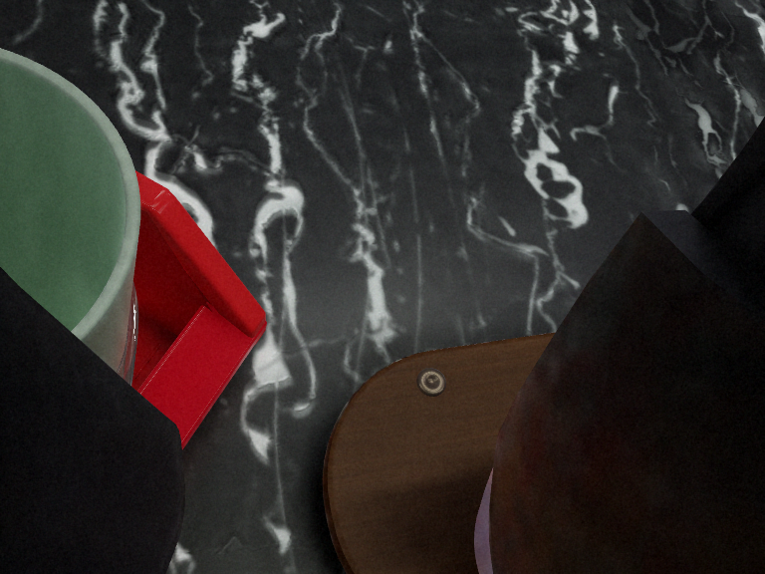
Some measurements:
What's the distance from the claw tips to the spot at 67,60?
0.316 m.
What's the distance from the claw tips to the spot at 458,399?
0.194 m.
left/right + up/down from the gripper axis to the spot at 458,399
0.031 m to the right / 0.088 m down.
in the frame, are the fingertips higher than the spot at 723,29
No.
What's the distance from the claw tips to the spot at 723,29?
0.437 m.
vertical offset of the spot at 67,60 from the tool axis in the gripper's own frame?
0.020 m up.
